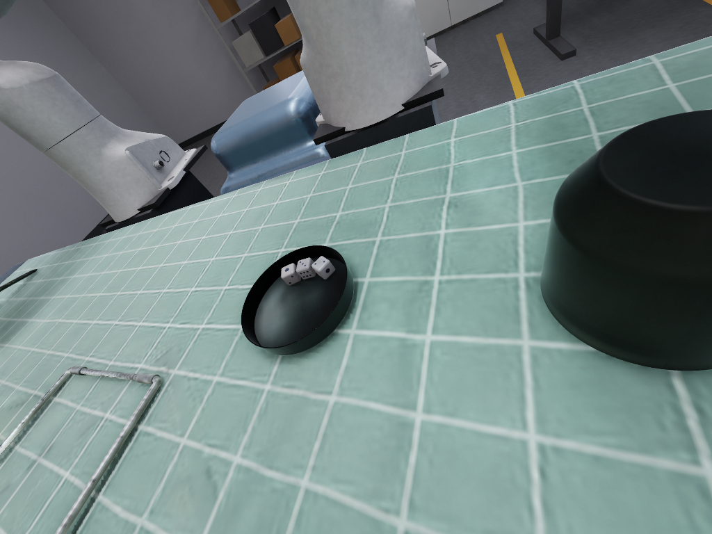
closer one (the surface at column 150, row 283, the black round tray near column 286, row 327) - the black round tray near column 286, row 327
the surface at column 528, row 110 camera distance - 0.25 meters
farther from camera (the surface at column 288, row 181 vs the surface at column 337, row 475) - the surface at column 288, row 181
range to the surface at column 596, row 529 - 0.09 meters
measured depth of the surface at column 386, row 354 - 0.16 meters
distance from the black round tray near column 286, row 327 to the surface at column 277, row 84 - 0.60 meters
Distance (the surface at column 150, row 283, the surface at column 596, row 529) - 0.40 meters
